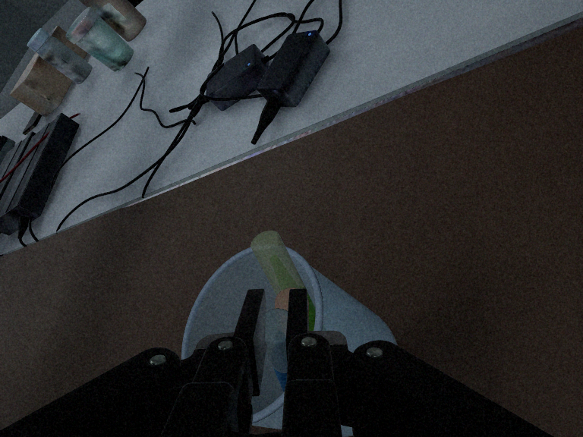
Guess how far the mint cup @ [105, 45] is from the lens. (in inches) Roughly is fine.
34 inches
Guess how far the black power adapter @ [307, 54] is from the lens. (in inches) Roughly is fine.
17 inches
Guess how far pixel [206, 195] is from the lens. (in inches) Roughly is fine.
18 inches
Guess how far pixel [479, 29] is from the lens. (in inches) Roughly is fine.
13 inches
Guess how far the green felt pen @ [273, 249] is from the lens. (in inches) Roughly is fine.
7 inches
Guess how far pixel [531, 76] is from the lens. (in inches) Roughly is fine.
11 inches
